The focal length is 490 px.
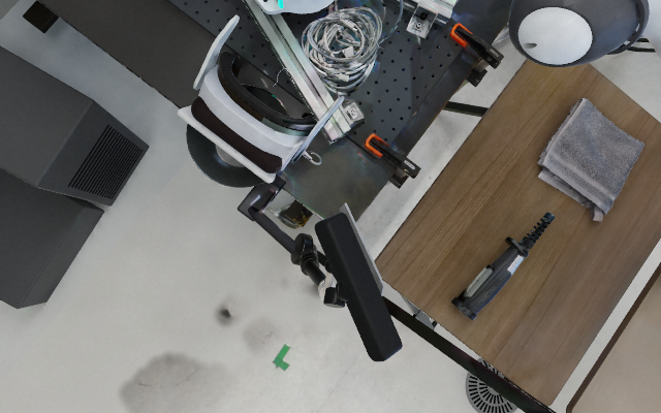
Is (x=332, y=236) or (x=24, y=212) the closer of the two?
(x=332, y=236)

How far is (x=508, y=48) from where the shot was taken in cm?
178.7

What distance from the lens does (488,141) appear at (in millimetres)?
992

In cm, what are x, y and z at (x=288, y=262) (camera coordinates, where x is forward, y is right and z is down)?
(162.9, -13.9, 18.7)

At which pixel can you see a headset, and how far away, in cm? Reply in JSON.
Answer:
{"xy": [261, 146], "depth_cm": 75.2}

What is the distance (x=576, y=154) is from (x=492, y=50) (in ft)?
0.95

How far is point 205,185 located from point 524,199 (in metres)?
1.02

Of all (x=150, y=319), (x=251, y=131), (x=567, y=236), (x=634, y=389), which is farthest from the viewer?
(x=150, y=319)

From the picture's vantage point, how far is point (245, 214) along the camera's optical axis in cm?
83.8

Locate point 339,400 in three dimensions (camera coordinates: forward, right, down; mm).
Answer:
(1610, 29, 637)

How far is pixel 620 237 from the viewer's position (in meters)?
1.01

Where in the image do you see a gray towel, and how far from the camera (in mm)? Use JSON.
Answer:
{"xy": [570, 162], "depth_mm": 989}

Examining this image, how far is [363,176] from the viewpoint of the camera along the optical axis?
2.895 ft

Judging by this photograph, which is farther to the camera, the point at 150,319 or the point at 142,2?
the point at 150,319

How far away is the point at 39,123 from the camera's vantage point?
1.08 m

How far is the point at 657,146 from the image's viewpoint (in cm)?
103.7

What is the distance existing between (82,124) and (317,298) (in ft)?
2.91

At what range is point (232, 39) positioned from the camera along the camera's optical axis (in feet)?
2.85

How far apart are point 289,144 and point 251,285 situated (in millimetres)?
951
